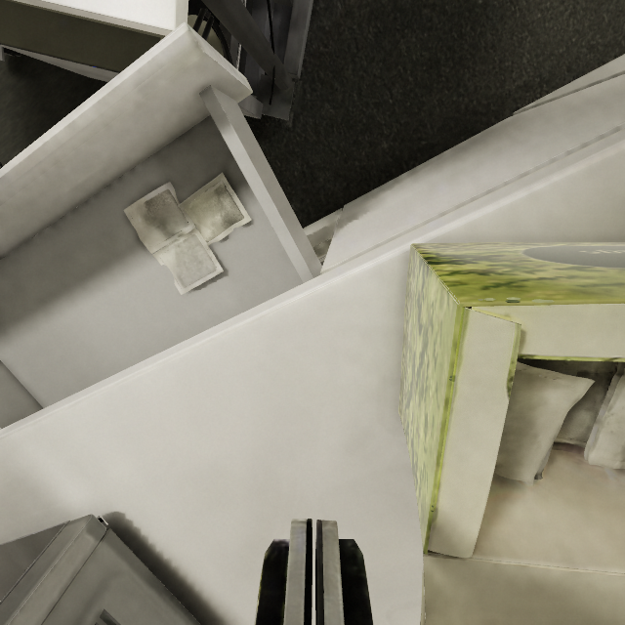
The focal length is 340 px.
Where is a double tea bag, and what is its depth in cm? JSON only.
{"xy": [188, 247], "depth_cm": 44.1}
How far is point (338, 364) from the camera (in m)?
0.271
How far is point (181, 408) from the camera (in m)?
0.306
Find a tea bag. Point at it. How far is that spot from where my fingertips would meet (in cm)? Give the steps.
Where the fingertips would meet: pixel (313, 538), depth ≈ 11.0 cm
Tea bag: pixel (214, 209), depth ≈ 42.0 cm
Ahead = object depth − fingertip depth = 42.0 − 11.0 = 31.0 cm
Right of the fingertips ≈ -12.0 cm
Down from the fingertips ≈ -19.8 cm
Straight-line distance = √(ahead² + right² + down²) = √(31.0² + (-12.0)² + (-19.8)²) = 38.7 cm
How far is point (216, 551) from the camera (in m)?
0.375
